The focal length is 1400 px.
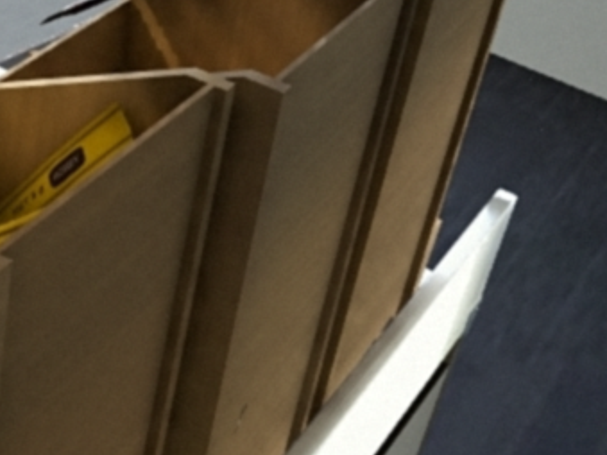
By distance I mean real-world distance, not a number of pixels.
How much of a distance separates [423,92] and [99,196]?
13.00 inches

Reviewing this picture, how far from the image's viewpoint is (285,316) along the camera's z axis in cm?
73.5

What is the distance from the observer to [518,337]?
2.544 metres

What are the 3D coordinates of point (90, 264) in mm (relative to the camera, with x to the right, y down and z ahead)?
(-79, 14, 514)

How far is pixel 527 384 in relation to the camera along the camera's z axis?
8.017ft

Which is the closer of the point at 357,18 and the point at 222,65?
the point at 357,18

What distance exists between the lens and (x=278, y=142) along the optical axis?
584 millimetres

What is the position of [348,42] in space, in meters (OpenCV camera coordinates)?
(0.020, -0.084, 0.639)

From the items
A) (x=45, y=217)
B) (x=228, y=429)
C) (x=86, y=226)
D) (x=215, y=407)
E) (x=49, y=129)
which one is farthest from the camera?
(x=228, y=429)

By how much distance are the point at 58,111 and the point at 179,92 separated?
6.5 cm

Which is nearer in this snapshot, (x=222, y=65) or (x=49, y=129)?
(x=49, y=129)

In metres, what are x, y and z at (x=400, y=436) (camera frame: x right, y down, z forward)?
(0.072, 0.157, 1.067)

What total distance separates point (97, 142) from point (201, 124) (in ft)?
0.171

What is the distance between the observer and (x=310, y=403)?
851 millimetres

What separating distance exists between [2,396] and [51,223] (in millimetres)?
69

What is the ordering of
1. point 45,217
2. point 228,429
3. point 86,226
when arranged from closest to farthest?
1. point 45,217
2. point 86,226
3. point 228,429

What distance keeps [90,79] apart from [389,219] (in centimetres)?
29.9

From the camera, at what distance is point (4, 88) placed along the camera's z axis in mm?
606

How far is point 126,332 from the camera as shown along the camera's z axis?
0.580 meters

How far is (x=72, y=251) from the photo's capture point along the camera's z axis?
0.494 metres

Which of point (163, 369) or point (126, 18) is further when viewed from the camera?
point (126, 18)

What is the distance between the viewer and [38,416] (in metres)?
0.528

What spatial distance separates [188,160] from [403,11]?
0.606ft
